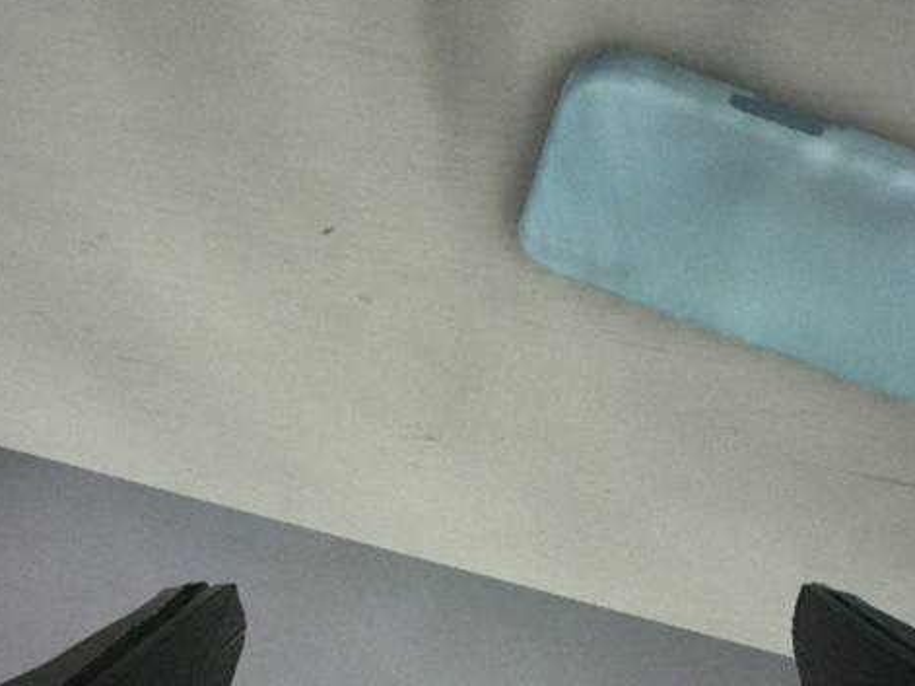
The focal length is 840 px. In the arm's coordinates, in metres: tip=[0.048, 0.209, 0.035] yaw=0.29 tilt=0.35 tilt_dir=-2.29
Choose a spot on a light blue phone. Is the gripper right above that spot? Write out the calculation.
Light blue phone: pixel (799, 208)
Spot straight below the gripper: (667, 46)
Error right in the picture ≈ 0.040 m
Error up in the picture ≈ -0.029 m
Picture right, in the arm's axes = (cos(yaw), sin(yaw)) = (cos(0.29), sin(0.29)) = (0.958, 0.286)
Picture up, in the arm's axes = (-sin(yaw), cos(yaw)) = (-0.286, 0.958)
Move = error right × picture right + error up × picture up = 0.040 × (0.958, 0.286) + (-0.029) × (-0.286, 0.958) = (0.047, -0.016) m
Target = tip + move = (0.048, 0.209) + (0.047, -0.016) = (0.095, 0.193) m
Length of the move = √(0.047² + (-0.016)²) = 0.050 m
Lined up (within 0.02 m)? 0.050 ≥ 0.02, so no
